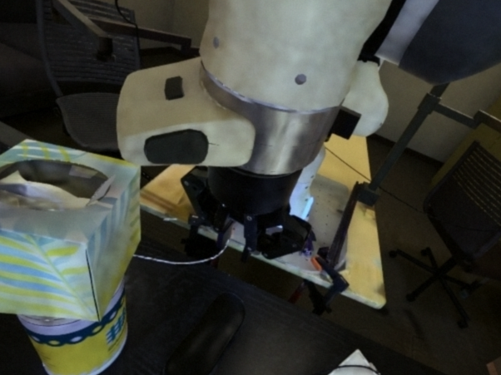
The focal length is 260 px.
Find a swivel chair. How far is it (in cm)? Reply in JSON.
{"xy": [54, 85], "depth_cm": 146.6}
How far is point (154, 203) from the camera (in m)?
0.652
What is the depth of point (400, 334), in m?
1.437
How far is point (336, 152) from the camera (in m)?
1.238
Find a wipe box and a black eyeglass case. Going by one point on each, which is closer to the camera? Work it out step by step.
Wipe box: at (50, 239), depth ≈ 19.3 cm
Black eyeglass case: at (230, 309), depth ≈ 48.3 cm
Depths: 19.3 < 48.3
Closer: wipe box
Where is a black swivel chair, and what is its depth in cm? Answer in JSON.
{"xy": [460, 208], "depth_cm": 139.2}
